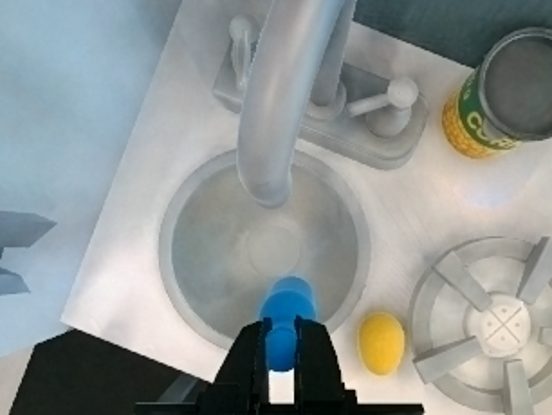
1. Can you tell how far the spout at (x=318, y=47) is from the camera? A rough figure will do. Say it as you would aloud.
ten centimetres
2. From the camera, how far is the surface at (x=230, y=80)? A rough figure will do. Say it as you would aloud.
twenty-five centimetres
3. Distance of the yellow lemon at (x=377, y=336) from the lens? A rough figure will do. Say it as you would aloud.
twenty-one centimetres
